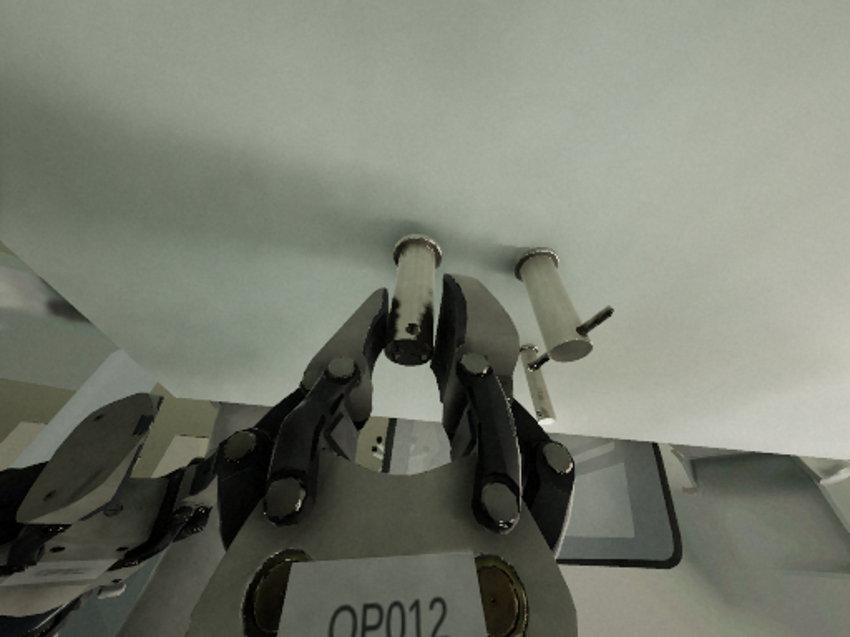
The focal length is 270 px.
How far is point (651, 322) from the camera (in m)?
0.211
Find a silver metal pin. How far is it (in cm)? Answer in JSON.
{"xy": [412, 339], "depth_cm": 10.0}
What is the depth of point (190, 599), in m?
0.295
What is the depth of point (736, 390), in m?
0.299
